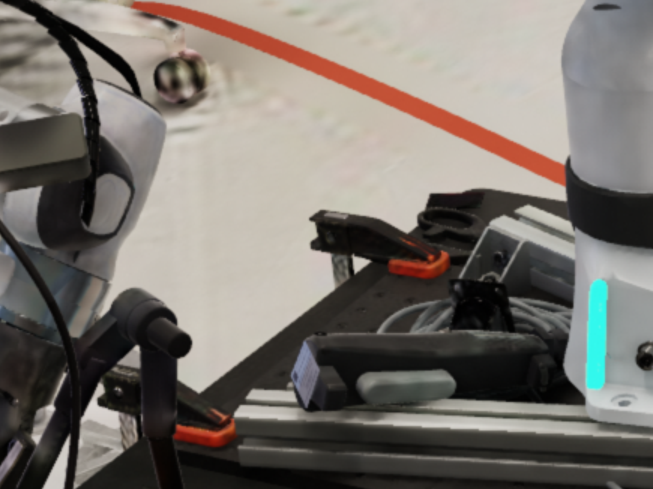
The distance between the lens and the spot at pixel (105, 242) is 2.52 m.
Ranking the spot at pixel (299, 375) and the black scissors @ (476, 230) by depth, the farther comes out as the black scissors @ (476, 230).
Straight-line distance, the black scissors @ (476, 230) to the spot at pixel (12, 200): 0.35 m.
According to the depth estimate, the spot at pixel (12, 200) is 2.45 m from the camera.
